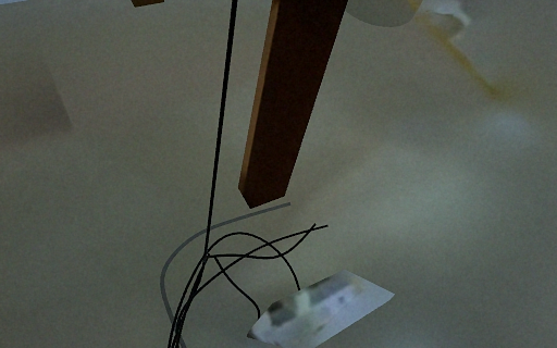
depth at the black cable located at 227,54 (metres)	0.51
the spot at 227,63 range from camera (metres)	0.51
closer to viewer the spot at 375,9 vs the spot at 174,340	spot at 174,340
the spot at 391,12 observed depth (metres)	1.45
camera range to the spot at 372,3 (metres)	1.43
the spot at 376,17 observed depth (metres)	1.47
